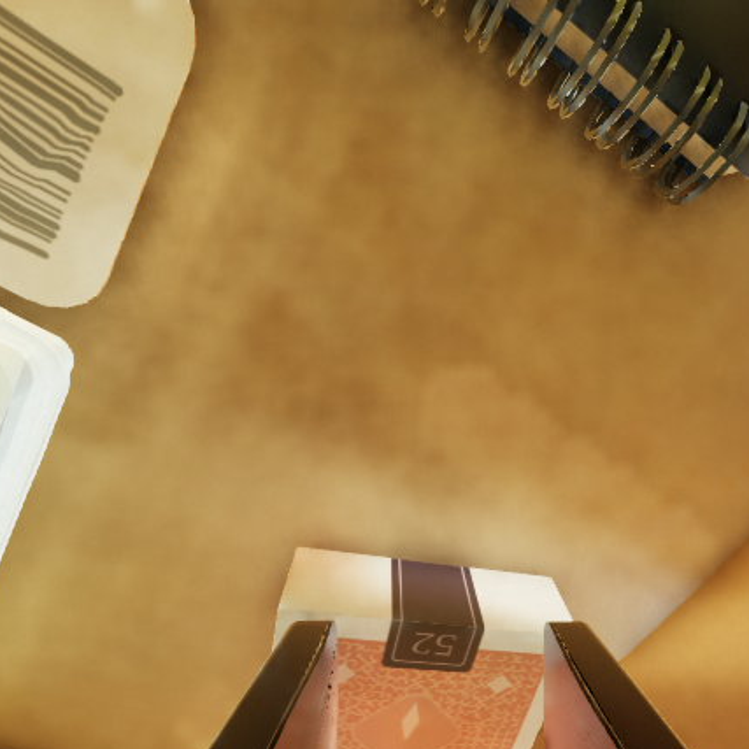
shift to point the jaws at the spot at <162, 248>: left by 5 centimeters, up by 7 centimeters
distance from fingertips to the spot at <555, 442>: 6 centimeters
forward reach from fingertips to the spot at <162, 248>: 1 centimeter
